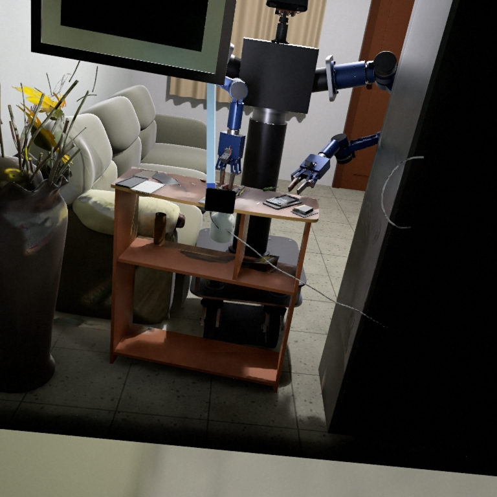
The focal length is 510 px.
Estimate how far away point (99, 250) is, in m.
2.146
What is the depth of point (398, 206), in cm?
150.5
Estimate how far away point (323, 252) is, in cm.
341.6
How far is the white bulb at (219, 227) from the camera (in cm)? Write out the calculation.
Real size ~ 7.0 cm
Edge pixels: (210, 226), (233, 229)
Size in the image = sqrt((233 - 210)**2 + (229 - 226)**2) = 23 px
Depth = focal length * real size / size in the image = 510 * 7.0 / 23 = 155.2 cm
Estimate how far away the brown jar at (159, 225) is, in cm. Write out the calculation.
Real size ~ 13.0 cm
Edge pixels: (158, 245), (160, 212)
Size in the image = sqrt((160 - 158)**2 + (245 - 212)**2) = 33 px
Depth = focal length * real size / size in the image = 510 * 13.0 / 33 = 200.9 cm
